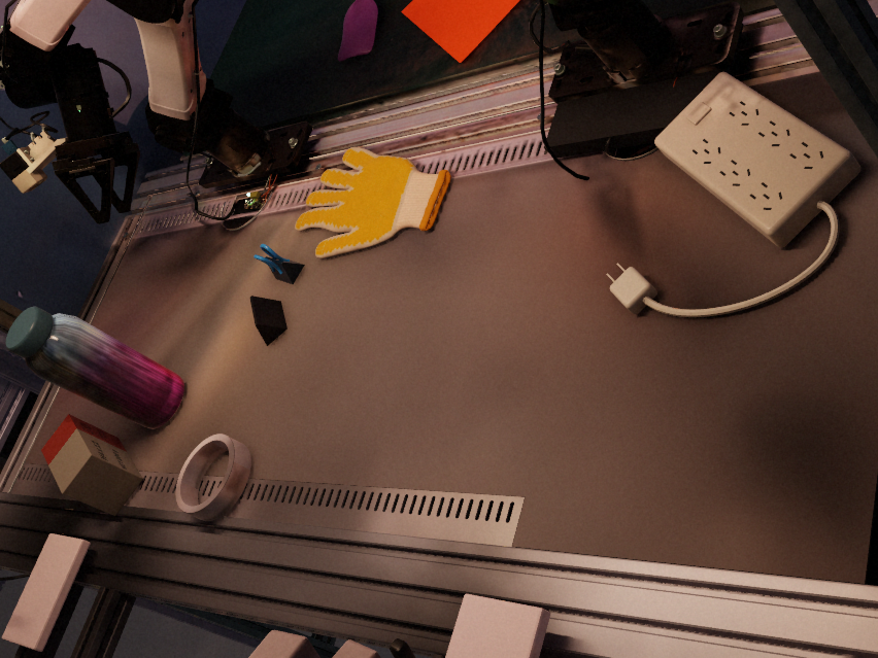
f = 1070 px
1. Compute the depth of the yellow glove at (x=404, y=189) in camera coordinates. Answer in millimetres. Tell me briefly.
From the viewpoint of this photo, the yellow glove at (x=404, y=189) is 1175 mm away.
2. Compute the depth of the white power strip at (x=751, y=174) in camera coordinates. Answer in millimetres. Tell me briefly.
From the viewpoint of this photo, the white power strip at (x=751, y=174) is 858 mm away.
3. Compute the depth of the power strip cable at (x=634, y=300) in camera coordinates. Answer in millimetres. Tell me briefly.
From the viewpoint of this photo, the power strip cable at (x=634, y=300) is 882 mm away.
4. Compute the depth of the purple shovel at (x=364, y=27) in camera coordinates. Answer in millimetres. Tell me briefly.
From the viewpoint of this photo, the purple shovel at (x=364, y=27) is 1421 mm away.
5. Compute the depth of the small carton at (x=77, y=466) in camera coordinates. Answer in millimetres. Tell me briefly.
From the viewpoint of this photo, the small carton at (x=77, y=466) is 1176 mm away.
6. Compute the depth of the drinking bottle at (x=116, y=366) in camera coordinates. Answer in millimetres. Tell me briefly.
From the viewpoint of this photo, the drinking bottle at (x=116, y=366) is 1187 mm away.
